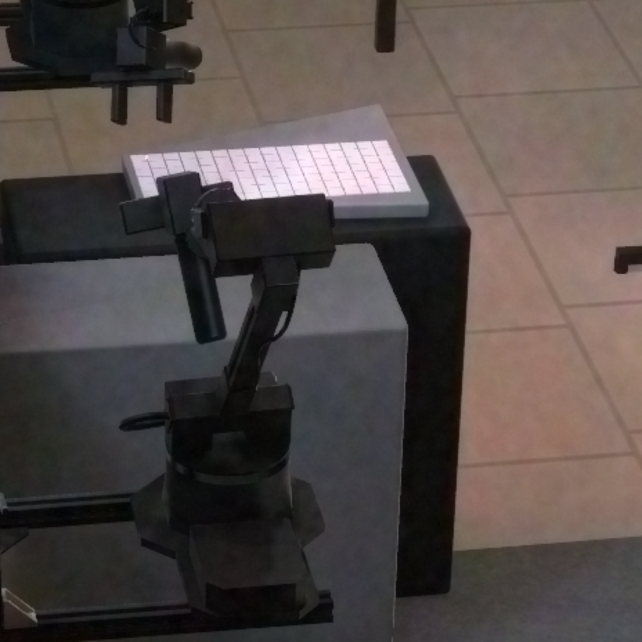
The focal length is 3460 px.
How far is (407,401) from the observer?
403.8 centimetres

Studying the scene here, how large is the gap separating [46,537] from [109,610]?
1044 mm

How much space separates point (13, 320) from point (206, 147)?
0.44 m

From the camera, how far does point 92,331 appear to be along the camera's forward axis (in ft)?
12.16

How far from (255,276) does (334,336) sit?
1.12 metres

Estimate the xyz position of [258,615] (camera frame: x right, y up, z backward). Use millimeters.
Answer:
(-50, -233, -2735)

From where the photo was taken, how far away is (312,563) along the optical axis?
3.86 m

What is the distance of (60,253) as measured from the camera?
3.86 meters

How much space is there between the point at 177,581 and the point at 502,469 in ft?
2.41

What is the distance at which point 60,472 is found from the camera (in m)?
3.75

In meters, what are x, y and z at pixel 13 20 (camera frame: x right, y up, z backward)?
(-0.335, 0.328, -3.774)

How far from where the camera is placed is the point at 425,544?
13.583ft

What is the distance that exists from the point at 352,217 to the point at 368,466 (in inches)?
12.22

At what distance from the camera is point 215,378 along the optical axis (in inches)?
111.93

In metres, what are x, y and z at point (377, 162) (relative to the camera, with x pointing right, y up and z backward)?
(0.065, 0.185, -4.037)

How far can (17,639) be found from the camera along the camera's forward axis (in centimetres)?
273.1

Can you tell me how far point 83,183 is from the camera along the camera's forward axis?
13.166 feet
